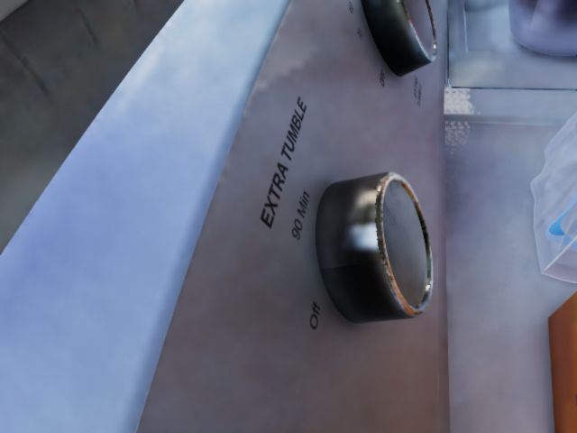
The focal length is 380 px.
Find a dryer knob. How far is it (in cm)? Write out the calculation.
Position in the image: (389, 232)
Edges: (361, 176), (385, 321)
Size in pixels = √((385 − 361)² + (321 − 176)²) = 147 px
True size ≈ 4.5 cm
Depth = focal length × true size ÷ size in pixels = 380 × 4.5 ÷ 147 = 11.6 cm
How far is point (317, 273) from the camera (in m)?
0.112
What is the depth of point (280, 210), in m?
0.102
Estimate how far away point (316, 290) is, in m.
0.109
